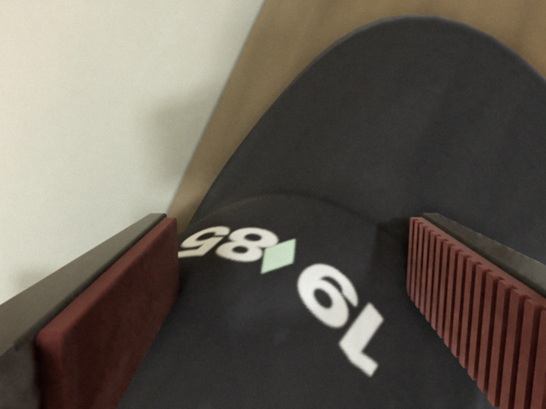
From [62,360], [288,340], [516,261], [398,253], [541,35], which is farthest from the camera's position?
[541,35]

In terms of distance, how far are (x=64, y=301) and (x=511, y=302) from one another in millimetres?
66

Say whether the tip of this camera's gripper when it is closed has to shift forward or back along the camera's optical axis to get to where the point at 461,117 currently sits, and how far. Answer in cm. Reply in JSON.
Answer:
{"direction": "forward", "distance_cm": 2.1}

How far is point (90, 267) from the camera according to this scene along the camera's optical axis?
7.9 centimetres

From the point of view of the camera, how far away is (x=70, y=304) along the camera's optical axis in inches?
2.57

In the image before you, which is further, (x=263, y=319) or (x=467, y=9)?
(x=467, y=9)

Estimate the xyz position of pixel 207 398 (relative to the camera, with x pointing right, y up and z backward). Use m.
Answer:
(-0.015, -0.043, -0.104)

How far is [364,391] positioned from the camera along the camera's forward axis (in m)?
0.11

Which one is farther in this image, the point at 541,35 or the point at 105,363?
the point at 541,35

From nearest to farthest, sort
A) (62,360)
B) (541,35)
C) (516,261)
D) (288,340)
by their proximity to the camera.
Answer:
1. (62,360)
2. (516,261)
3. (288,340)
4. (541,35)

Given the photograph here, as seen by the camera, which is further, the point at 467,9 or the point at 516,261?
the point at 467,9

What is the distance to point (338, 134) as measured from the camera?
162 millimetres

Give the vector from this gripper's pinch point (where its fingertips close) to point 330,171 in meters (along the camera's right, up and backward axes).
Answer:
(0.014, 0.024, -0.026)

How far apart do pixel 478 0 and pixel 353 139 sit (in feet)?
0.32

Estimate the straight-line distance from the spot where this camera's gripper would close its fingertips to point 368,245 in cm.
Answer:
2.2

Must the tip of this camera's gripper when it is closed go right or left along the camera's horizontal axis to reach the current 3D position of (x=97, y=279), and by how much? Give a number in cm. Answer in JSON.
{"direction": "left", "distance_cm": 3.4}

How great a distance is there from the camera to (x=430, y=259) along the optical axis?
108 millimetres

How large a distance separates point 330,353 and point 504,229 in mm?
69

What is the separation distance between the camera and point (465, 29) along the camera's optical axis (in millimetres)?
162

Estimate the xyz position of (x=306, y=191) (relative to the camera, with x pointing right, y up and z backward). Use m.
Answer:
(0.011, 0.004, -0.156)

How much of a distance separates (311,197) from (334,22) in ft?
0.36

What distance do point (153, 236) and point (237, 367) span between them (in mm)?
36

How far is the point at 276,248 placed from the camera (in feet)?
0.43

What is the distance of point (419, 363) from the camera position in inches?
4.55

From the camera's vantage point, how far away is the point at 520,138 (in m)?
0.15

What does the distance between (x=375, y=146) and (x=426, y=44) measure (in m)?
0.04

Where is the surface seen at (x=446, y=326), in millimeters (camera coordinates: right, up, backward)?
(36, -26, -98)
